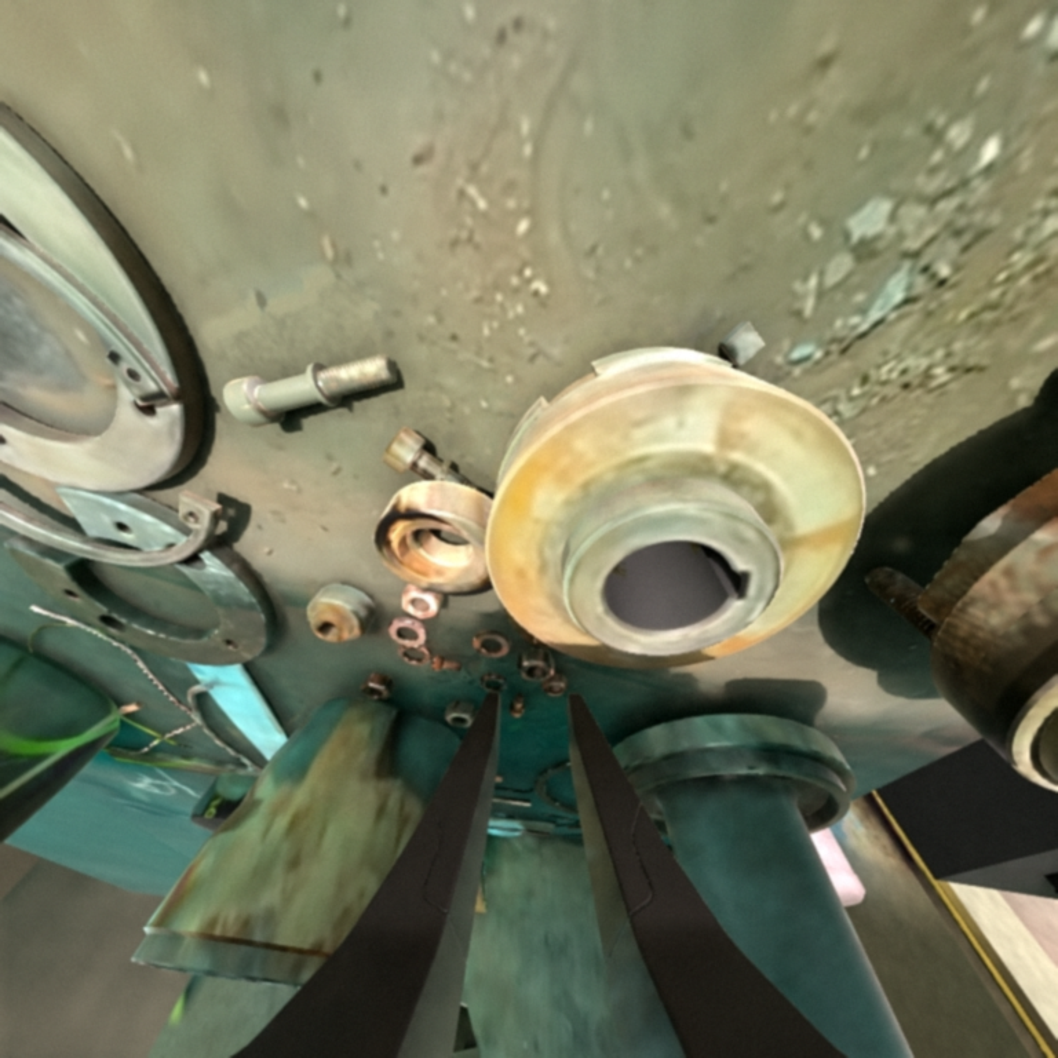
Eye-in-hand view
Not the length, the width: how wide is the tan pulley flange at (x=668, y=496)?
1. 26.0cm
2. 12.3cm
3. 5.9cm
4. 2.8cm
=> 3
